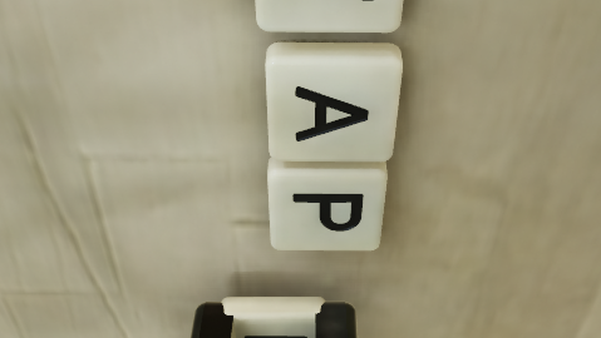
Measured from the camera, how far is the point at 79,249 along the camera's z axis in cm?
12.6

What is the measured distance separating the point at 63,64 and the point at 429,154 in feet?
0.189

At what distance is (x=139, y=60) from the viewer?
0.099m

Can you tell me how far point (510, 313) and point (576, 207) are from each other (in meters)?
0.031

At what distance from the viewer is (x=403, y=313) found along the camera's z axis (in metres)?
0.138

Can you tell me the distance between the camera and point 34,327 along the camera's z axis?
143mm

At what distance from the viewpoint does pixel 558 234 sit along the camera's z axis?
0.400 feet

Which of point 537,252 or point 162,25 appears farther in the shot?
point 537,252

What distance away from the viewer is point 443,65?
0.099 m

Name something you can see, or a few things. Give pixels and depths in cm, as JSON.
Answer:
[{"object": "letter block", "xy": [348, 117], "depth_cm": 9.9}]

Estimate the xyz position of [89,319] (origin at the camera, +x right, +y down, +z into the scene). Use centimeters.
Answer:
(-4.3, 3.1, 14.1)

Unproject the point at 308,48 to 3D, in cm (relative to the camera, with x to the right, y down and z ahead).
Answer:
(0.1, -1.7, 9.4)

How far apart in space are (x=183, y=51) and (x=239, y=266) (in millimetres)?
47

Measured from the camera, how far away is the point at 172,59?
0.099m

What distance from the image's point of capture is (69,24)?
0.095m

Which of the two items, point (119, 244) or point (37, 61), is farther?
point (119, 244)

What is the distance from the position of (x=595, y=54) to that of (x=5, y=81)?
0.086m
